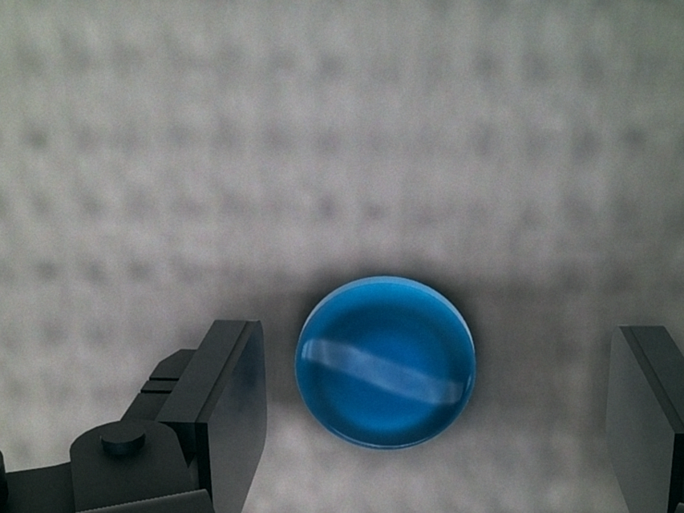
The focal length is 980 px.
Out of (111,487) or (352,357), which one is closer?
(111,487)

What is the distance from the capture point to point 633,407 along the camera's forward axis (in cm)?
13.4

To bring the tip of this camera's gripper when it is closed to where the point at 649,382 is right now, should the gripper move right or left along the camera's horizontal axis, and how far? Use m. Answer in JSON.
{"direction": "right", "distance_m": 0.025}

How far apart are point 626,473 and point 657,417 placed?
0.021 metres

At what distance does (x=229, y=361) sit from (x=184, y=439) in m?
0.018

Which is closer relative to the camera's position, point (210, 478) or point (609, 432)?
point (210, 478)

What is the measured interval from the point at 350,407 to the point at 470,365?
2.1cm

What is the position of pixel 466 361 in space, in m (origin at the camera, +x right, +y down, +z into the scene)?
(0.020, 0.017, 0.159)

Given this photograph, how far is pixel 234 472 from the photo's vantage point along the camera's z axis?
0.438 ft

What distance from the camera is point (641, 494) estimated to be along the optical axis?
0.129 metres

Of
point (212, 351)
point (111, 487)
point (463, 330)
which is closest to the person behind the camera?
point (111, 487)

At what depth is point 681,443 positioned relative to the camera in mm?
113

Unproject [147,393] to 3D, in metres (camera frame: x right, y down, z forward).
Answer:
(-0.027, 0.019, 0.136)

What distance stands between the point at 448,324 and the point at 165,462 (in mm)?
64

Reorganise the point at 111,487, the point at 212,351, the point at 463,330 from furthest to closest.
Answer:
the point at 463,330
the point at 212,351
the point at 111,487

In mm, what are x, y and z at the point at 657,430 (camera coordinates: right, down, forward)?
(39, 21, 120)

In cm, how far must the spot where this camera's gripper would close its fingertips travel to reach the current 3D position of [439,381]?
0.9

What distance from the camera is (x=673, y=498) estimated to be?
115 mm

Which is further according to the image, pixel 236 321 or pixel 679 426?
pixel 236 321

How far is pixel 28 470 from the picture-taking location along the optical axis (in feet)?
0.379

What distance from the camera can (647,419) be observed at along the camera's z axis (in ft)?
0.413

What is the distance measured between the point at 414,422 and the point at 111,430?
0.211 ft

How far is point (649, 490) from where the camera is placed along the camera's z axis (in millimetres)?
124

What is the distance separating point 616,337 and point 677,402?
2.7 centimetres

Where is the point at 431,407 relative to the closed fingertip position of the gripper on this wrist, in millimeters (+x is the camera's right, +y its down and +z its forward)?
(0, 5, 11)

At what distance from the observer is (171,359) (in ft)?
0.477
